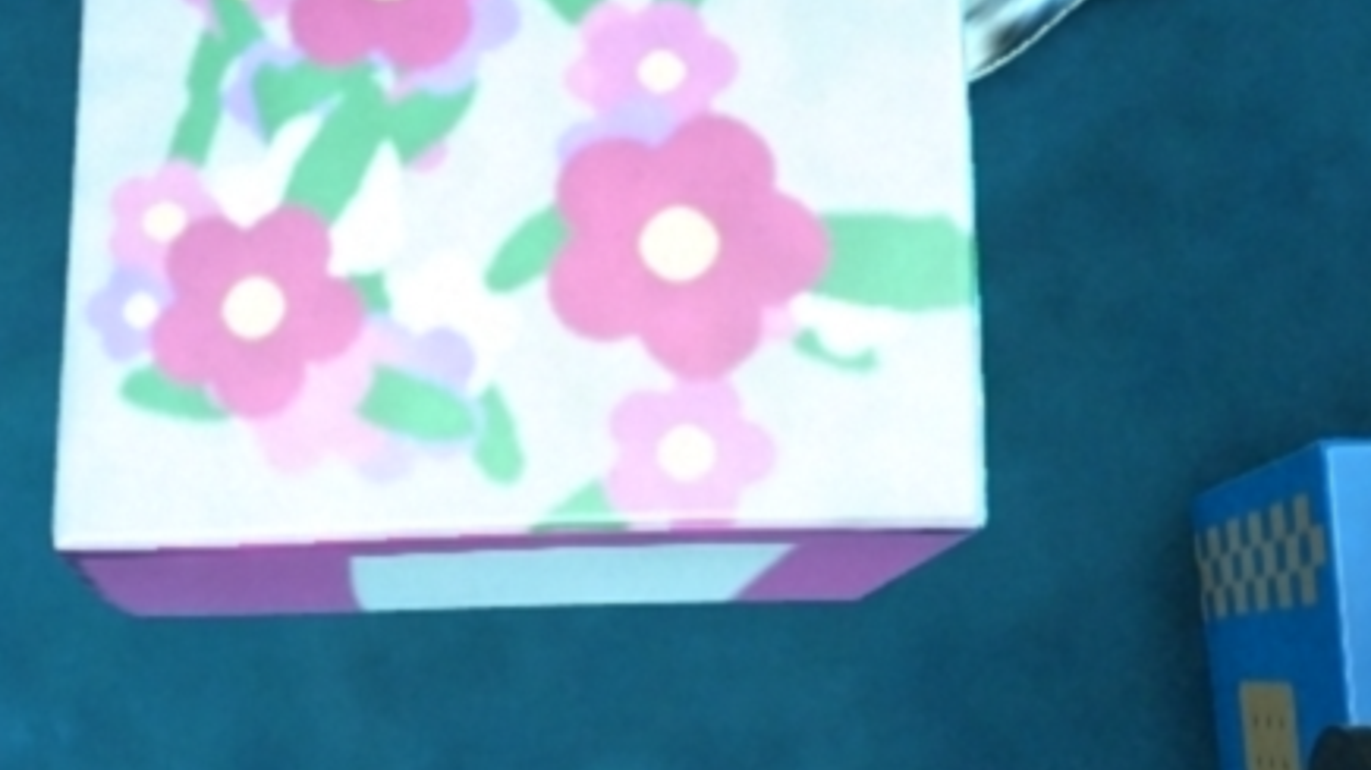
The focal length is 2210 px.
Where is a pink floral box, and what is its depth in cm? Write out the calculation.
Pixel: (643, 224)
Endpoints: (79, 103), (967, 103)
Size in pixels = 967 - 79 = 888 px
Physical size: about 5.7 cm
Depth = focal length * physical size / size in pixels = 2210 * 5.7 / 888 = 14.2 cm
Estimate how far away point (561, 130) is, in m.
0.141
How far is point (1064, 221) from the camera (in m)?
0.301
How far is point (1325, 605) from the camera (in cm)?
24.3
